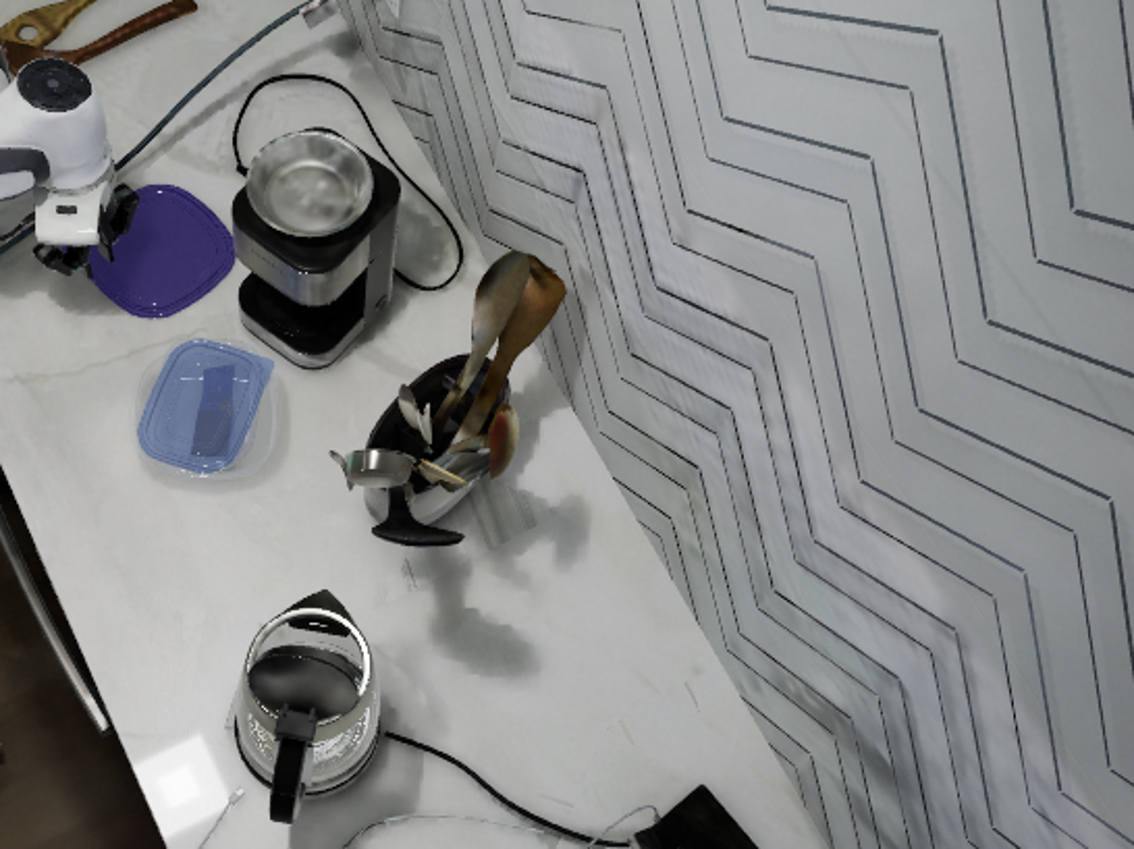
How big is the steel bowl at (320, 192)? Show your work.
True span ≈ 13.8 cm
Edges: (245, 183), (373, 183)
Span in the image = 373 − 245 = 128 px
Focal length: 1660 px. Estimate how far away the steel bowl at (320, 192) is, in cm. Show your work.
Distance from the camera = focal length × true span ÷ span in the image = 1660 × 13.8 ÷ 128 = 179.0 cm
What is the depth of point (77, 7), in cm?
219.2
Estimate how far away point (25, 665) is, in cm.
270.8
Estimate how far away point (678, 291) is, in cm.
161.4
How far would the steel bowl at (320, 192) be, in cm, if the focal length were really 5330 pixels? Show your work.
Distance from the camera = focal length × true span ÷ span in the image = 5330 × 13.8 ÷ 128 = 574.6 cm
